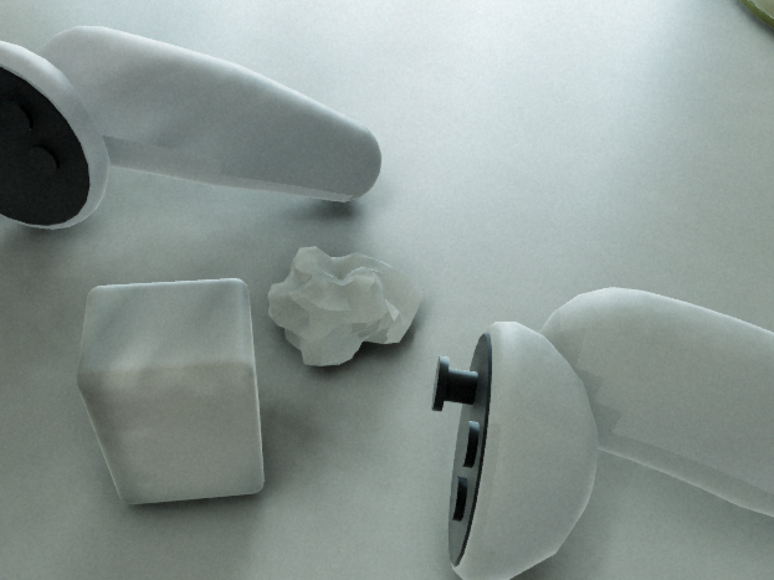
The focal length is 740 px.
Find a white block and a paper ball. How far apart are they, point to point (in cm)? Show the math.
White block: at (132, 388), depth ≈ 14.5 cm
Paper ball: at (358, 303), depth ≈ 20.2 cm
Offset in the image plane ≈ 5.0 cm
Depth offset = 20.2 − 14.5 = 5.7 cm
Distance = √(offset in the image plane² + depth offset²) = √(5.0² + 5.7²) = 7.6 cm
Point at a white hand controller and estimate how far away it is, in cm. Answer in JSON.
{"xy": [63, 138], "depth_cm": 21.0}
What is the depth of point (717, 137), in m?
0.298
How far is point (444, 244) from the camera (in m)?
0.247
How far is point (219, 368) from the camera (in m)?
0.146
